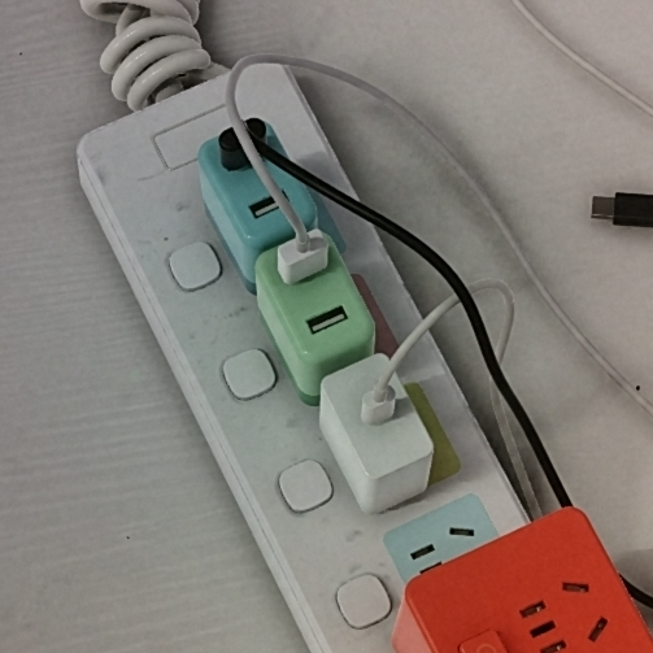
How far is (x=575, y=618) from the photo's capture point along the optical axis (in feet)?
2.273

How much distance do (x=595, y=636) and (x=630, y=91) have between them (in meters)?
0.231

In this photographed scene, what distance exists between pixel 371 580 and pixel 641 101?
0.205 m

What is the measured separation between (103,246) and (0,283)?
0.122 feet

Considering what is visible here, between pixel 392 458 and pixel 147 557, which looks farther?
pixel 147 557

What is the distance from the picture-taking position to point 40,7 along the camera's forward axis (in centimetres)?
85.7

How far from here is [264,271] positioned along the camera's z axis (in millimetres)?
743

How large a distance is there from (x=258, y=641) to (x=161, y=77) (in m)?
0.194

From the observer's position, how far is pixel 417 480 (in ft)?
2.460

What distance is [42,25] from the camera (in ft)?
2.803

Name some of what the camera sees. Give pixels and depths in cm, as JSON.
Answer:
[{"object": "black usb cable", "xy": [278, 161], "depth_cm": 69.4}, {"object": "white usb connector", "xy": [294, 268], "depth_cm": 72.8}, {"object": "red cube plug adapter", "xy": [574, 652], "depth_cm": 68.9}, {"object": "white plug", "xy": [377, 473], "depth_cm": 72.6}, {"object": "white charging cable", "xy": [290, 213], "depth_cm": 69.0}]

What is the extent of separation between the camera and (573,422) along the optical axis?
806 millimetres

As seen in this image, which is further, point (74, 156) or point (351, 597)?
point (74, 156)

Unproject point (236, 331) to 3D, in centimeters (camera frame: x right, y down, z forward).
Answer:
(-2.9, 0.2, 78.5)

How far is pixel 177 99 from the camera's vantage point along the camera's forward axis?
0.814 m

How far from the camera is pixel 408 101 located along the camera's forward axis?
0.846 metres

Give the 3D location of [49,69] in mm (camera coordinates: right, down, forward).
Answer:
(-97, -90, 848)

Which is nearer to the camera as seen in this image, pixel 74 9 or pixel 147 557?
pixel 147 557
